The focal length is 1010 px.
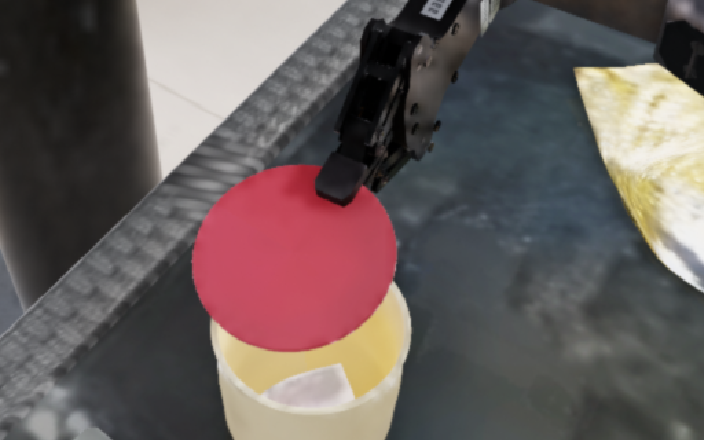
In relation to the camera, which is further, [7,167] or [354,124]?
[7,167]

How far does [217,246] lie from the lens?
0.443 meters

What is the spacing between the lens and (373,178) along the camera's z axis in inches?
18.65

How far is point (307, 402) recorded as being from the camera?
0.524 meters

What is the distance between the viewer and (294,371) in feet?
1.770

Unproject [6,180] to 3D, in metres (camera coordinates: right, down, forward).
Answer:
(-0.223, -0.025, 0.647)

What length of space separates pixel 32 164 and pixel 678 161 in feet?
1.313

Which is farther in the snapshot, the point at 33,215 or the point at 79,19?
the point at 33,215

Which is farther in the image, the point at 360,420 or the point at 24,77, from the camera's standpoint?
the point at 24,77

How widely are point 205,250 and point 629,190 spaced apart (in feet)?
0.954

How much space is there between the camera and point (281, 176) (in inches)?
18.01

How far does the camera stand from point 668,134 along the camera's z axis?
25.59 inches

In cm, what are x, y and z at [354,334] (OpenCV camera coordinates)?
(0.1, 6.1, 53.9)

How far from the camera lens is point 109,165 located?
656 mm

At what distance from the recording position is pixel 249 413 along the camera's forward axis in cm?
46.2

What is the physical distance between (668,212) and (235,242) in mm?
285

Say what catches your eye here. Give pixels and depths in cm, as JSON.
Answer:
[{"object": "red round coaster", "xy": [272, 268], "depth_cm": 43.6}]

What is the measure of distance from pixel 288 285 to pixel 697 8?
21.9 cm
